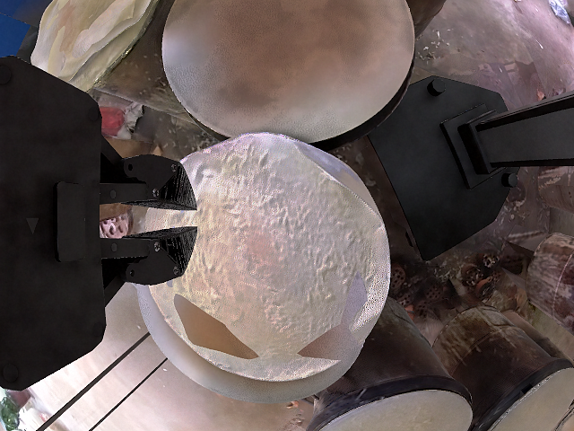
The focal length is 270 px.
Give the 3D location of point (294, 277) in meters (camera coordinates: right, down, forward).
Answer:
(0.011, 0.085, 0.364)

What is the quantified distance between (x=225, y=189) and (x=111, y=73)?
0.379 meters

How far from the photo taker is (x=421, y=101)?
0.771m

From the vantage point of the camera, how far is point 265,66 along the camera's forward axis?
332mm

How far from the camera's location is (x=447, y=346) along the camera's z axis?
776 millimetres

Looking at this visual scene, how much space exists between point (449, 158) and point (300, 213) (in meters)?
0.715

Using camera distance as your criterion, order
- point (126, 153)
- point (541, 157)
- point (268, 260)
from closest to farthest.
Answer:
1. point (268, 260)
2. point (541, 157)
3. point (126, 153)

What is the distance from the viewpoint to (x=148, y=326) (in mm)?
428

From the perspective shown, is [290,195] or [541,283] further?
[541,283]

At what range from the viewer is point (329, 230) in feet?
1.167

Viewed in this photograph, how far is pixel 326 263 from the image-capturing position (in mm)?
359

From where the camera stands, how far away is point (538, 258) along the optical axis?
2.423ft

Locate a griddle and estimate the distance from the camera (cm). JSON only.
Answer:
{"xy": [348, 353], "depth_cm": 38.3}

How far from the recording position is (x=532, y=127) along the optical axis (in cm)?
41.2

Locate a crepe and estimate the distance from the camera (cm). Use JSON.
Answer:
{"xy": [282, 193], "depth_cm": 35.7}

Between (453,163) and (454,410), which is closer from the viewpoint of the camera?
(454,410)

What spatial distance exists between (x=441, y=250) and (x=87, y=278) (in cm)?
98.2

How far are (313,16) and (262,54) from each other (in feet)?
0.314

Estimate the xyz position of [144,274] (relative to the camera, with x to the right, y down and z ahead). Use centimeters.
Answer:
(-6.8, 2.8, 11.4)
